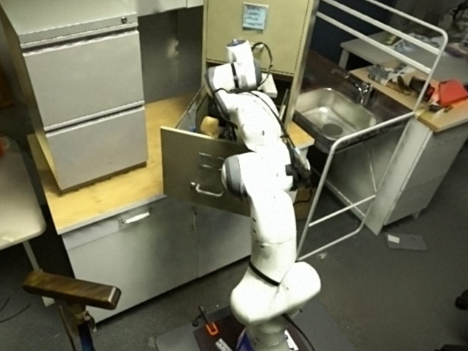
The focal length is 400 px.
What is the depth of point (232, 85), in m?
1.22
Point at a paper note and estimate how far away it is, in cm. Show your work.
Pixel: (256, 22)
Endpoints: (253, 28), (256, 6)
Size in the image = √((256 − 253)² + (28 − 6)²) = 22 px
True size ≈ 7.4 cm
Distance from the camera = focal length × true size / size in the image = 400 × 7.4 / 22 = 134.5 cm
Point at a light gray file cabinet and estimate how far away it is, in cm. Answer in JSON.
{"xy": [76, 132], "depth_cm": 144.1}
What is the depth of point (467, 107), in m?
2.15
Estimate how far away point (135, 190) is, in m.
1.63
